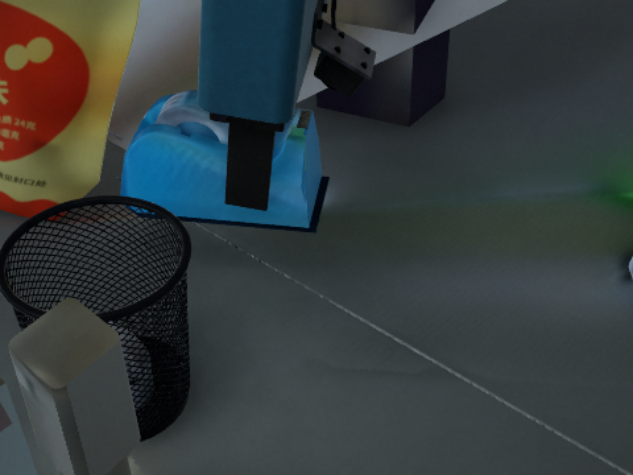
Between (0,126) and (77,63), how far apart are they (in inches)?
2.83

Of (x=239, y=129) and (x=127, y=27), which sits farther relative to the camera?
(x=127, y=27)

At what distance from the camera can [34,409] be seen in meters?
0.398

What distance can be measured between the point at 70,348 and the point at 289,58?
170 mm

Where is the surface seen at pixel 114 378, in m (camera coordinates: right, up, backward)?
(-0.076, -0.053, -0.391)

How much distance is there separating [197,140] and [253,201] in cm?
4.6

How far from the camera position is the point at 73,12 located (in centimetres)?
58.9

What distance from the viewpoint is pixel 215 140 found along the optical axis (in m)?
0.607

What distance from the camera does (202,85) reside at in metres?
0.488

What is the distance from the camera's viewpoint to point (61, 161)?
0.639m

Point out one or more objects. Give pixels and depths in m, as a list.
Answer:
- black mesh pen cup (164,412): 0.537 m

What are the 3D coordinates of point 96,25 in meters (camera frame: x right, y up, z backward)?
(-0.125, 0.120, -0.592)

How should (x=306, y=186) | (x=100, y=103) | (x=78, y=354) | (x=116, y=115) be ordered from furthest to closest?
(x=116, y=115) → (x=100, y=103) → (x=306, y=186) → (x=78, y=354)

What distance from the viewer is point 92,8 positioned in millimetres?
587

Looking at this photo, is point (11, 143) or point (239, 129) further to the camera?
point (11, 143)

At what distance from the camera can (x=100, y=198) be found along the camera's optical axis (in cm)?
52.2

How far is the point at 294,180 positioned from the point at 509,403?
0.545 feet

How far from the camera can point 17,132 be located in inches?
25.11
